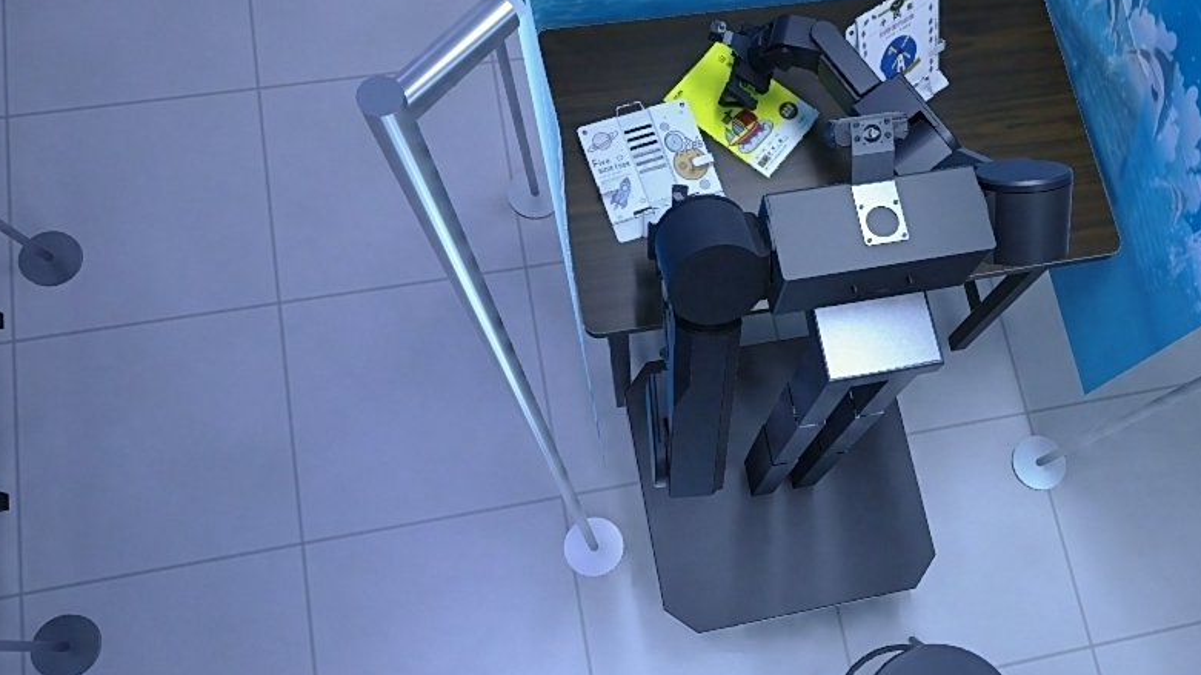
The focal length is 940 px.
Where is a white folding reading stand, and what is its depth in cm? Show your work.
Position in the image: (637, 188)
Opposite edges: (597, 185), (704, 142)
Size in pixels = sqrt((704 - 597)^2 + (185 - 142)^2) = 115 px
Actual size ≈ 21.0 cm
Depth = focal length * actual size / size in pixels = 940 * 21.0 / 115 = 171.7 cm
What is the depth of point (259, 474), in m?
2.215
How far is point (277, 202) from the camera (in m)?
2.381
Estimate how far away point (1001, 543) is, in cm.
235.5
